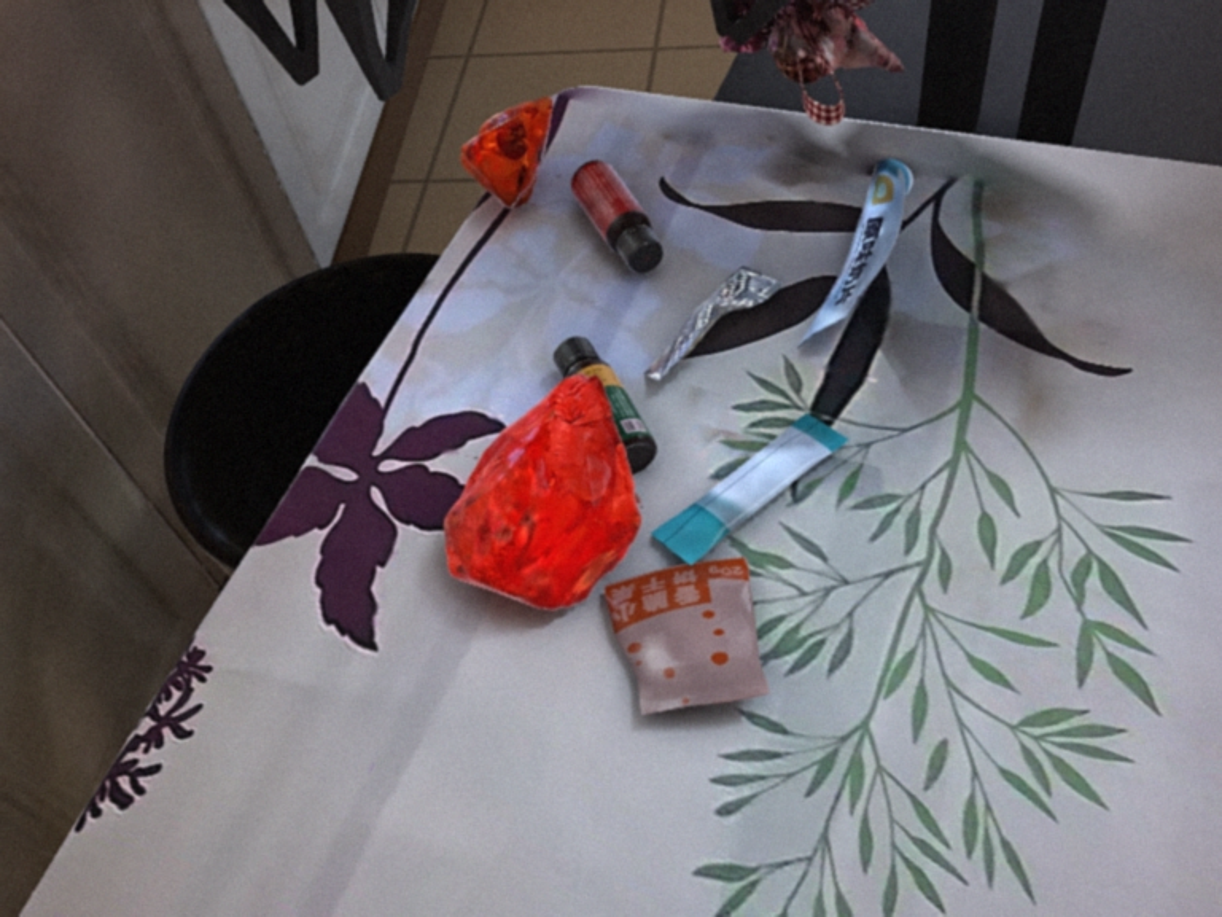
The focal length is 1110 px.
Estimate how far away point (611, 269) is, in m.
0.575
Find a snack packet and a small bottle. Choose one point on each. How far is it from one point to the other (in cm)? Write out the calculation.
Snack packet: at (708, 626), depth ~ 43.2 cm
Small bottle: at (616, 202), depth ~ 56.7 cm
Offset in the image plane ~ 19.8 cm
Depth offset = 56.7 - 43.2 = 13.5 cm
Total distance = sqrt(offset in the image plane**2 + depth offset**2) = sqrt(19.8**2 + 13.5**2) = 24.0 cm
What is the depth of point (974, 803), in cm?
39.1
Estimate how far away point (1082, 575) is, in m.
0.437
